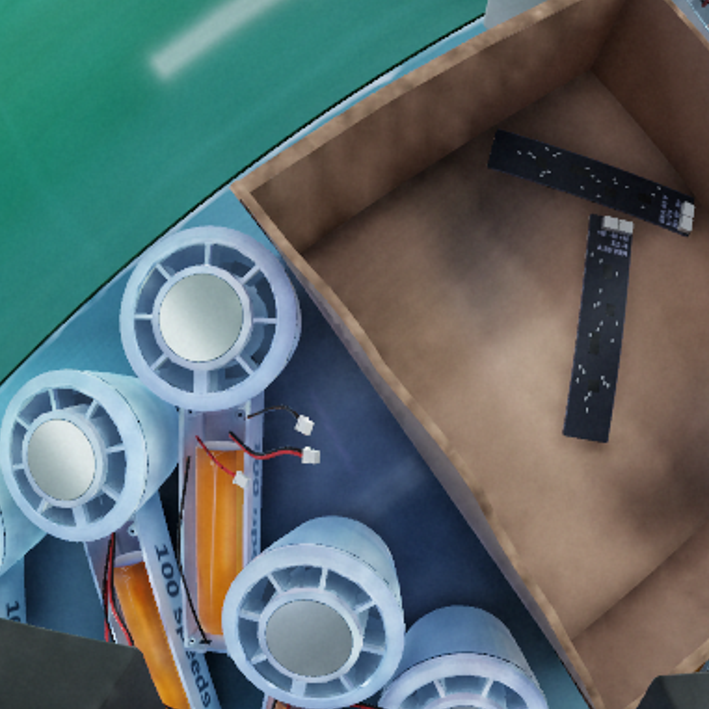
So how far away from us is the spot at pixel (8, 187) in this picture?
Maybe 26.5 cm.
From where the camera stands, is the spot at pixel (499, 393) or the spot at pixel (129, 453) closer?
That would be the spot at pixel (129, 453).
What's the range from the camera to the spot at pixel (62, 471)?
Somewhere near 18.0 cm.
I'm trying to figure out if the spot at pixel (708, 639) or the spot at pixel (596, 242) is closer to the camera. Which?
The spot at pixel (708, 639) is closest.
